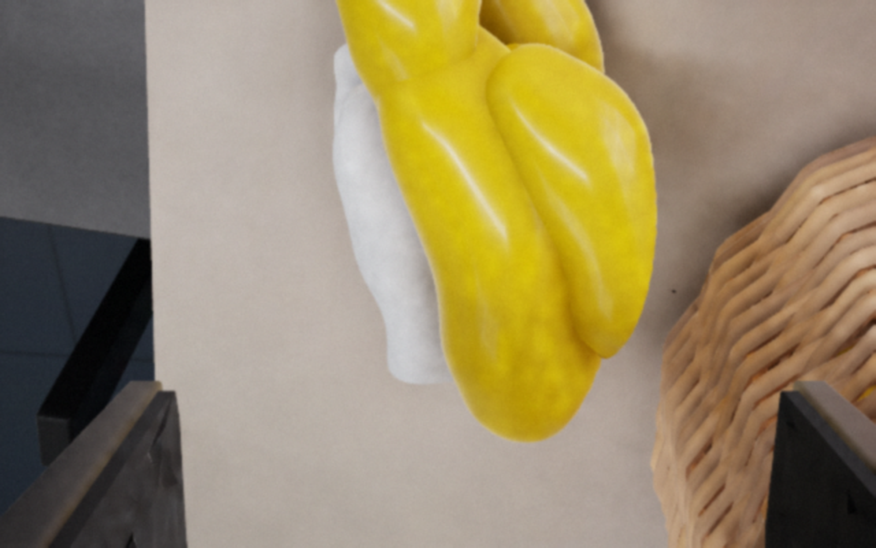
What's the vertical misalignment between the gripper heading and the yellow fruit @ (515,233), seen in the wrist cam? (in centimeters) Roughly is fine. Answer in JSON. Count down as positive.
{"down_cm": -2}
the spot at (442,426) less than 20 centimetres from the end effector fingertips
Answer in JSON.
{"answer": true}
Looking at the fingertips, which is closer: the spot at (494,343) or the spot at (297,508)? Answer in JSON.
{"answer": "spot at (494,343)"}
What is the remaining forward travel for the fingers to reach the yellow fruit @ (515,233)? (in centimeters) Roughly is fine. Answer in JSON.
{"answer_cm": 5}
